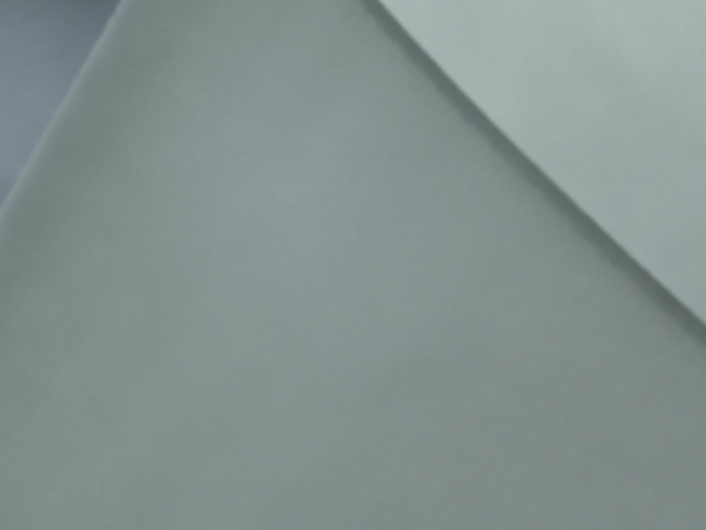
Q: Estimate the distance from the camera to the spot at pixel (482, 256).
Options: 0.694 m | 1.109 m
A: 0.694 m
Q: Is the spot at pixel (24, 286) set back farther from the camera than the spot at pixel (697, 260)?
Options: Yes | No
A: Yes
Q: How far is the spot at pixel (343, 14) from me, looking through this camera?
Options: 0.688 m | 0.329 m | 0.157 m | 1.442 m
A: 0.688 m
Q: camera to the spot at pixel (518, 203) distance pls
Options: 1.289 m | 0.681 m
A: 0.681 m
